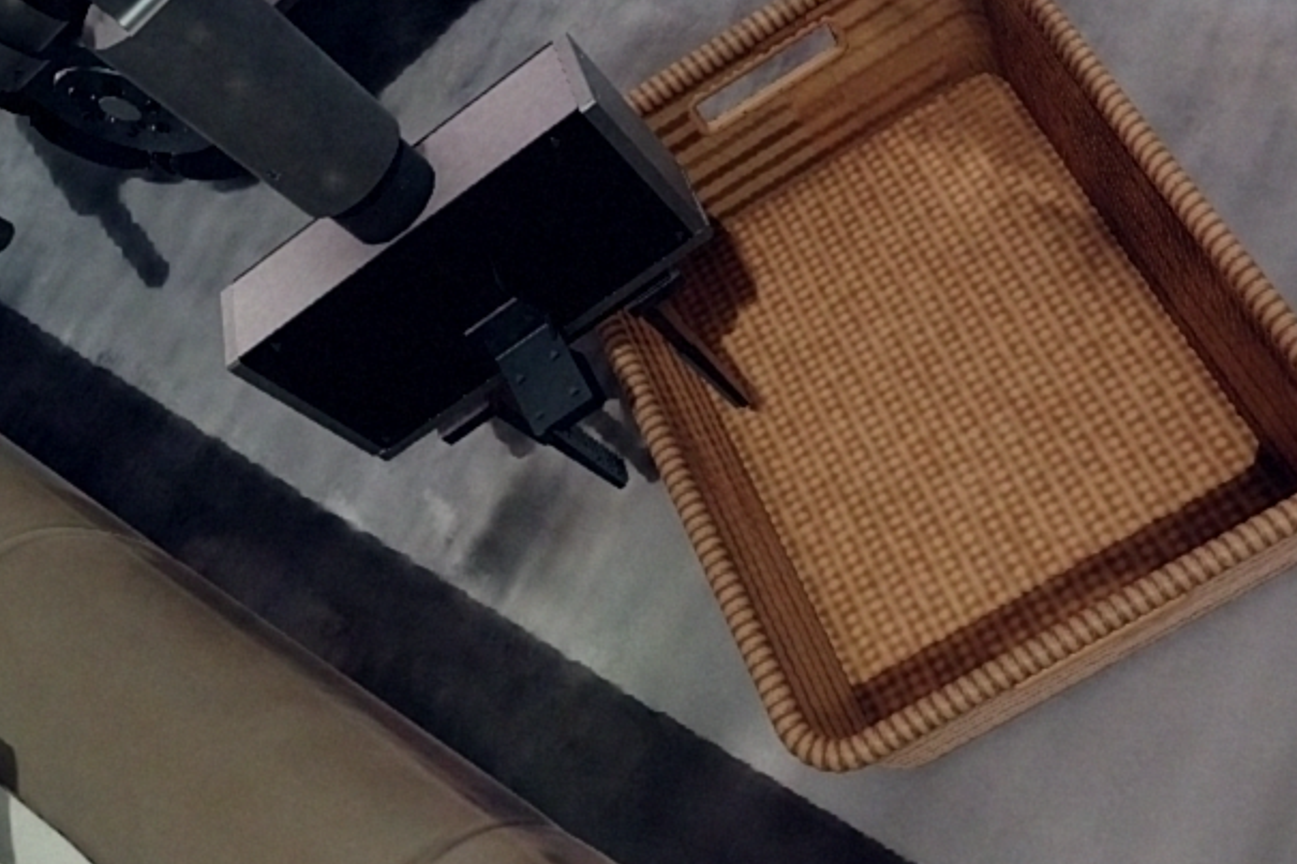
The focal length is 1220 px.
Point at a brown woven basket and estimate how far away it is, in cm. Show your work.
Location: (918, 530)
Endpoints: (731, 28), (1126, 657)
Apparent size = √((1126 − 731)² + (657 − 28)²) = 743 px
Real size ≈ 34.4 cm
Depth = focal length × real size ÷ apparent size = 1220 × 34.4 ÷ 743 = 56.5 cm
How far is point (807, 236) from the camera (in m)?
0.67
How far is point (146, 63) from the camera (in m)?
0.34
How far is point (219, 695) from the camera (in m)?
0.40
